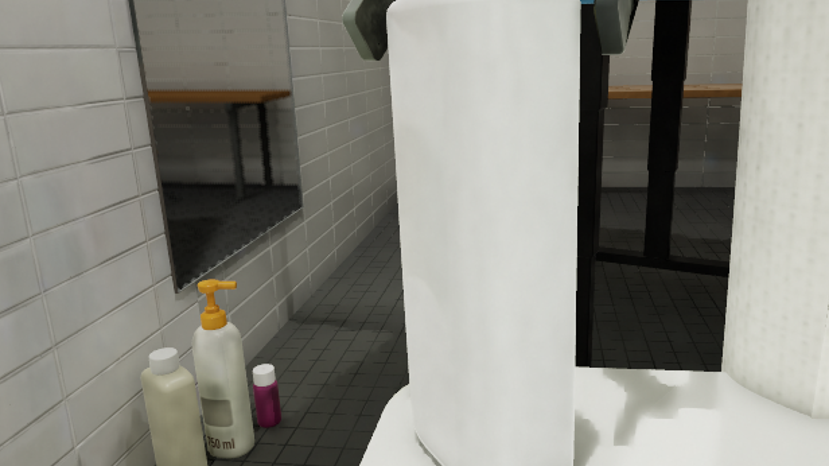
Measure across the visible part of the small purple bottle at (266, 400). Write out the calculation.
Actual span ≈ 11.2 cm
Endpoints: (262, 365), (270, 426)
Apparent span = sqrt((270 - 262)^2 + (426 - 365)^2) = 62 px
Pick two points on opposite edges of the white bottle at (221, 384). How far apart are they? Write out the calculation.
Actual span ≈ 30.5 cm
Endpoints: (210, 278), (230, 457)
Apparent span = sqrt((230 - 210)^2 + (457 - 278)^2) = 180 px
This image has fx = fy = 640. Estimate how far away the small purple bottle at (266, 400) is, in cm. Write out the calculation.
Distance = focal length * actual span / apparent span = 640 * 11.2 / 62 = 115.6 cm
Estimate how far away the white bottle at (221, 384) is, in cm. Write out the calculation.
Distance = focal length * actual span / apparent span = 640 * 30.5 / 180 = 108.4 cm
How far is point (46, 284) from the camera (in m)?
0.819
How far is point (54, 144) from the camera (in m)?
0.828
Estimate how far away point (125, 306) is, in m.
0.977
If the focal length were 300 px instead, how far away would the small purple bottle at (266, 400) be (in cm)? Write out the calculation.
Distance = focal length * actual span / apparent span = 300 * 11.2 / 62 = 54.2 cm
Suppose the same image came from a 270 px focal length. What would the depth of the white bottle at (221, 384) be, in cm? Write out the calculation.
Distance = focal length * actual span / apparent span = 270 * 30.5 / 180 = 45.8 cm
